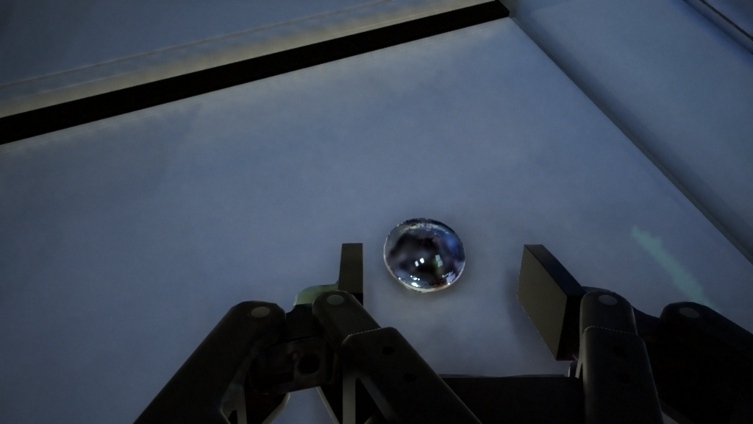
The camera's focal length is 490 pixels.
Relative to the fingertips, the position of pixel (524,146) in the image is higher.
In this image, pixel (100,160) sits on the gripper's left.
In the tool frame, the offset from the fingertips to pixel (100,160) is 5.9 inches to the left, 0.9 inches up and 2.8 inches forward.
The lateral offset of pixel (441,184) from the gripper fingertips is 0.4 inches to the right.
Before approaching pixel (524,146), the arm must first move 2.2 inches to the right and 1.0 inches up.
